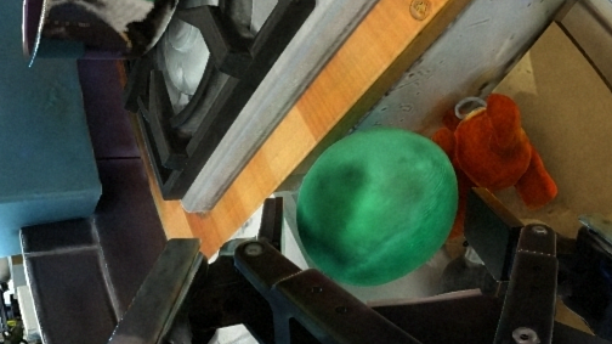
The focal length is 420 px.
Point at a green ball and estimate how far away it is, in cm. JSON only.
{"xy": [394, 197], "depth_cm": 13.4}
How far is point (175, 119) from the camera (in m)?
0.199
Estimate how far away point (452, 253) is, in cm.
23.3
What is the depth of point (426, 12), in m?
0.134
